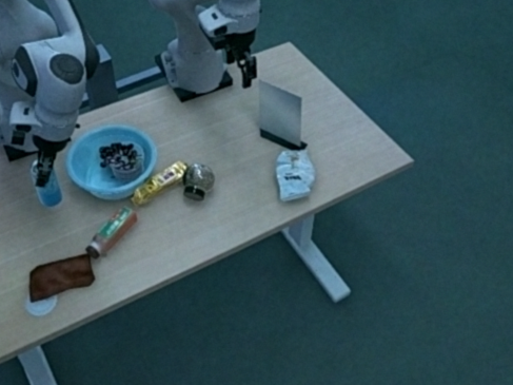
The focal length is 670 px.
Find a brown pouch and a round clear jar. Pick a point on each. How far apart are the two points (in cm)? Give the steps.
Brown pouch: pixel (72, 271), depth ≈ 156.5 cm
Round clear jar: pixel (204, 173), depth ≈ 169.0 cm
Difference in the image plane ≈ 37.3 cm
Depth difference = 169.0 − 156.5 = 12.5 cm
Straight-line distance = √(difference in the image plane² + depth difference²) = √(37.3² + 12.5²) = 39.3 cm
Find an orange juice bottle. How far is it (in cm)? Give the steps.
Location: (113, 235)
Opposite edges: (96, 247), (133, 211)
Apparent span = √((133 − 96)² + (247 − 211)²) = 52 px
Actual span ≈ 12.5 cm
Depth = focal length × actual span ÷ apparent span = 670 × 12.5 ÷ 52 = 161.1 cm
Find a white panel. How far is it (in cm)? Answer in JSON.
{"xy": [281, 127], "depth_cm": 183.8}
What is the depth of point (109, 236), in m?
1.60
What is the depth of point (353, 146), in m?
1.88
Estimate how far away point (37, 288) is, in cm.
153.3
